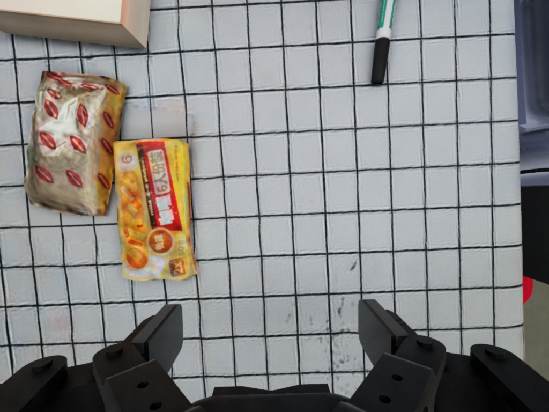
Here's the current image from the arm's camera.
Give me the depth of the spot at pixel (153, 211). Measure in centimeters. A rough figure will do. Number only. 30
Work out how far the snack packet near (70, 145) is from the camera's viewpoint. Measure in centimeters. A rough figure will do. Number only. 30
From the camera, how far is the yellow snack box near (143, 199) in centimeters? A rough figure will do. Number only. 30
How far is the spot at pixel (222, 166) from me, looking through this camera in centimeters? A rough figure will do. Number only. 32
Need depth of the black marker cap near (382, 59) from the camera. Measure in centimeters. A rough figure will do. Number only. 30
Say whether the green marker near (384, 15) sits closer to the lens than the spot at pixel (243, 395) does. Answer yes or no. No
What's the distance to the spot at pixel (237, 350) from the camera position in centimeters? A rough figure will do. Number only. 33
